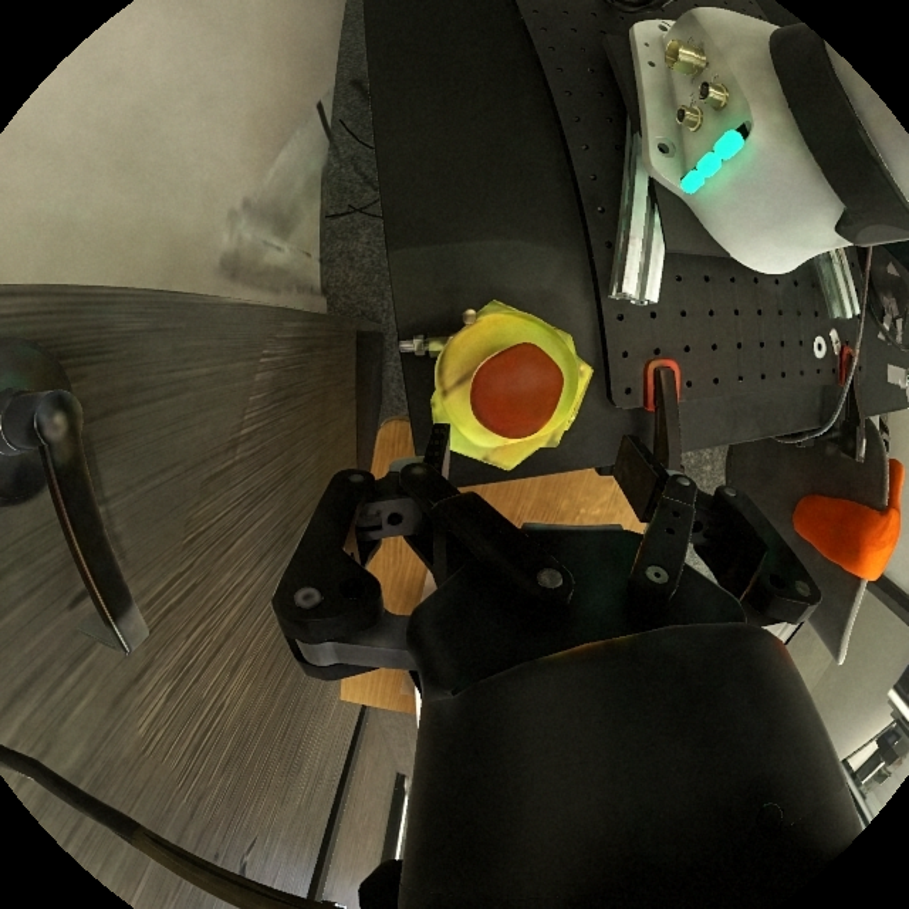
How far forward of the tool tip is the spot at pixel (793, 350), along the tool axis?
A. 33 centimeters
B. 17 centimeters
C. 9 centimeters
C
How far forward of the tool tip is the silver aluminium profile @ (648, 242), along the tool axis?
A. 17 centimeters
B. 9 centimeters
B
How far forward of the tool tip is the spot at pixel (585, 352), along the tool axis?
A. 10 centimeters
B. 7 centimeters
A
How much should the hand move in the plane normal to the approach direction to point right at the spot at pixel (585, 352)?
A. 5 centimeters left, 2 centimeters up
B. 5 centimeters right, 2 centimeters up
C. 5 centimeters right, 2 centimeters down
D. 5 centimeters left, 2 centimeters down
B
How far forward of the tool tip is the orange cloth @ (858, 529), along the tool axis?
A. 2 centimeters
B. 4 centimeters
B
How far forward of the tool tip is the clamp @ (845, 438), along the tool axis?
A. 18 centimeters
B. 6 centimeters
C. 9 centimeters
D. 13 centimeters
B
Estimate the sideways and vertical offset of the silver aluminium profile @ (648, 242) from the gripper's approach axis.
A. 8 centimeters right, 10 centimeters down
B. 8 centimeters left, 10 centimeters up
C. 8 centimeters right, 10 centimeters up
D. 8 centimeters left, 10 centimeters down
C
